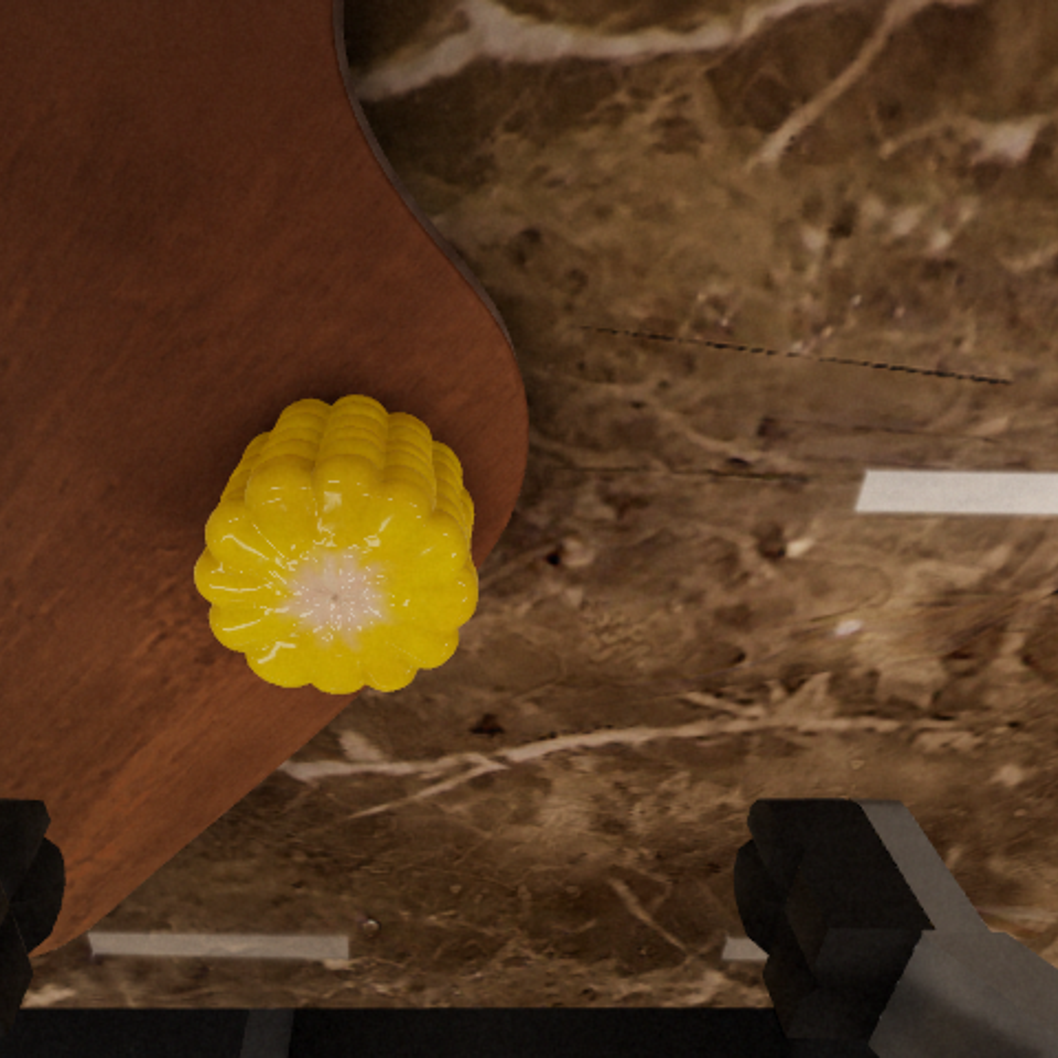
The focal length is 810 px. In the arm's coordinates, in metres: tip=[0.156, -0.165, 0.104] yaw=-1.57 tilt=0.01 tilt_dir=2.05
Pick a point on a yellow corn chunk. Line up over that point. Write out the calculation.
Yellow corn chunk: at (338, 492)
Going straight down, the gripper lands at: (407, 616)
Offset right in the picture ≈ -0.010 m
Offset up in the picture ≈ 0.023 m
Picture right, in the arm's axes = (cos(yaw), sin(yaw)) = (cos(-1.57), sin(-1.57)) = (0.001, -1.000)
Picture up, in the arm's axes = (-sin(yaw), cos(yaw)) = (1.000, 0.001)
Move = offset right · picture right + offset up · picture up = -0.010 · (0.001, -1.000) + 0.023 · (1.000, 0.001) = (0.023, 0.010) m
Target = tip + move = (0.156, -0.165) + (0.023, 0.010) = (0.179, -0.155) m
Length of the move = √(0.023² + 0.010²) = 0.025 m
Lined up to begin with (within 0.02 m)? 0.025 ≥ 0.02, so no
